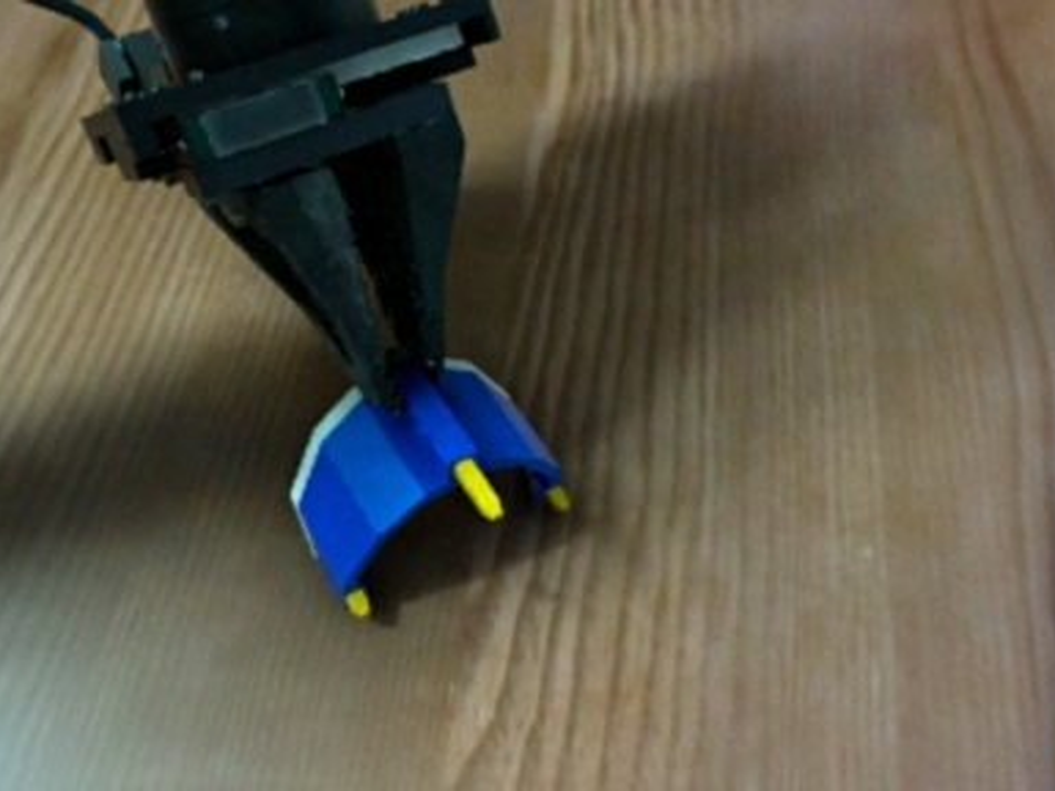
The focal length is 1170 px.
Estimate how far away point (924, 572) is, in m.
0.408
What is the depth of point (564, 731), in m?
0.357
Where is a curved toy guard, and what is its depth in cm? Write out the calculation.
Position in the image: (396, 457)
Opposite edges: (302, 523), (516, 409)
Size in the image = sqrt((516 - 302)**2 + (523 - 409)**2) = 242 px
Real size ~ 7.5 cm
Distance = focal length * real size / size in the image = 1170 * 7.5 / 242 = 36.3 cm
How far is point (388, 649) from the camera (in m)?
0.361
